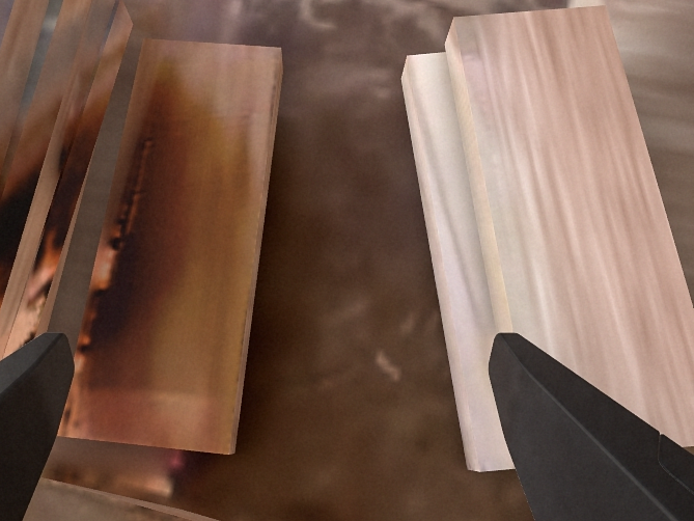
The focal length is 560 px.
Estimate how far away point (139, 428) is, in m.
0.233
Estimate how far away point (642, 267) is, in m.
0.228
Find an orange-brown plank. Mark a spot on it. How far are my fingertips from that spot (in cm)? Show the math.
Where the fingertips would meet: pixel (281, 353), depth ≈ 11.6 cm
Orange-brown plank: pixel (207, 114), depth ≈ 27.7 cm
Ahead = object depth - fingertip depth = 27.7 - 11.6 = 16.1 cm
Right of the fingertips ≈ -4.0 cm
Down from the fingertips ≈ -9.2 cm
Total distance = √(ahead² + right² + down²) = √(16.1² + (-4.0)² + (-9.2)²) = 19.0 cm
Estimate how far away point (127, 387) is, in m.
0.239
